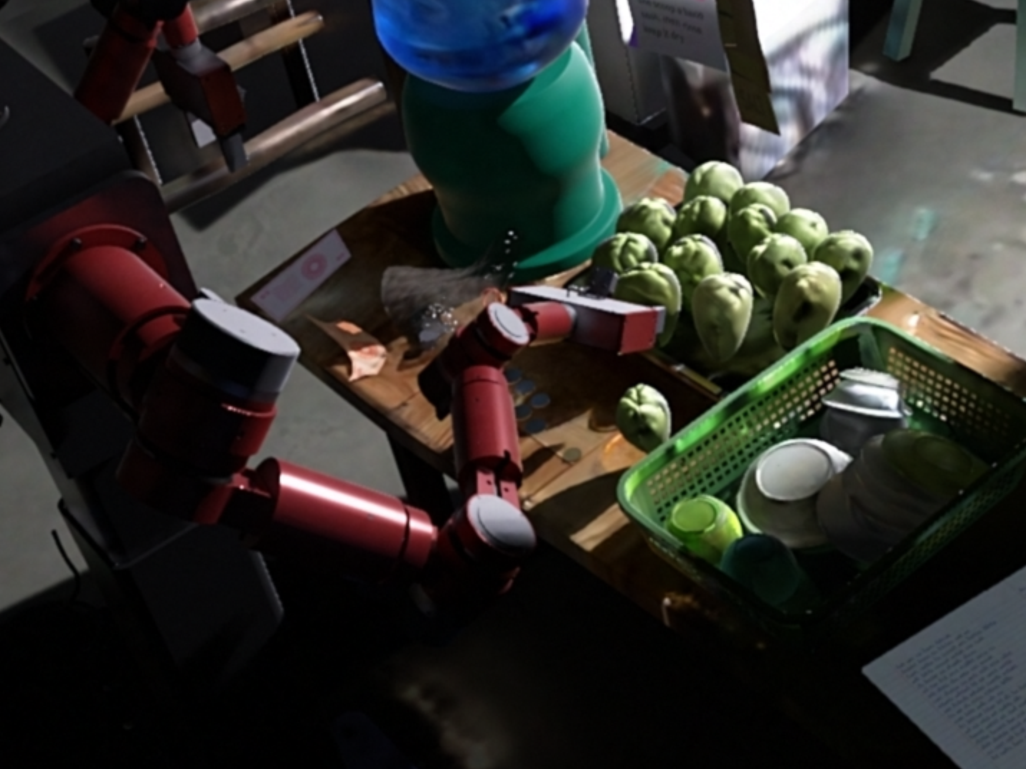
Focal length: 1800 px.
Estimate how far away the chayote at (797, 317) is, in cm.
214.5
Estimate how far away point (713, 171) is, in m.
2.254
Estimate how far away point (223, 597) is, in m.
2.122
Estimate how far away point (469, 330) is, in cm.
185.1
